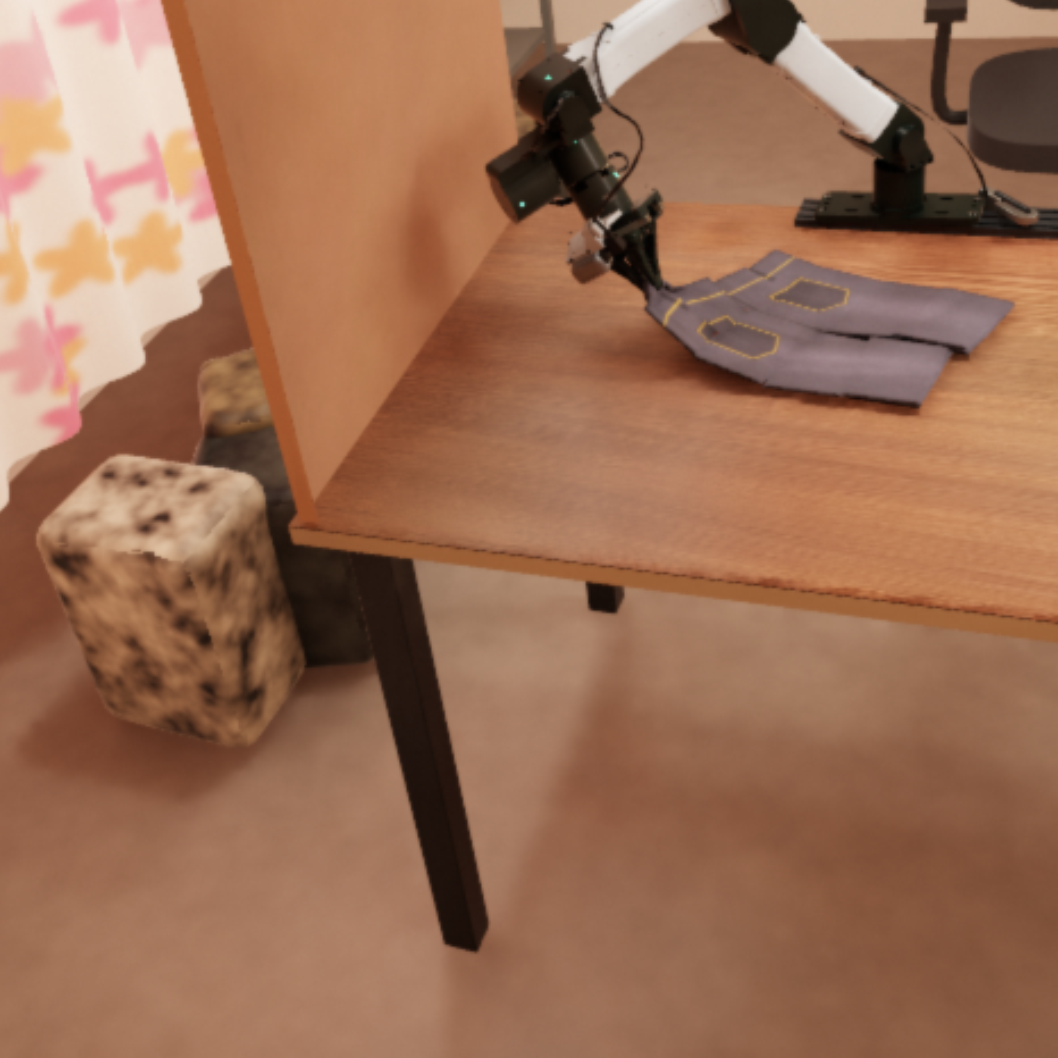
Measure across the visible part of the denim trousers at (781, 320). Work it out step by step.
True size ≈ 34.0 cm
Edges: (643, 290), (948, 357)
Apparent size = sqrt((948 - 643)^2 + (357 - 290)^2) = 312 px
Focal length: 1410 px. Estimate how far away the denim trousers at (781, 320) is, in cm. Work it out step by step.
Distance = focal length * true size / apparent size = 1410 * 34.0 / 312 = 153.7 cm
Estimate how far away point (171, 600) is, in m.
2.082
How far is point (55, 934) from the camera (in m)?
2.055
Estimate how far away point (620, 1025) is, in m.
1.796
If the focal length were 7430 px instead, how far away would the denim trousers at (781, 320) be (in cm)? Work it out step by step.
Distance = focal length * true size / apparent size = 7430 * 34.0 / 312 = 809.7 cm
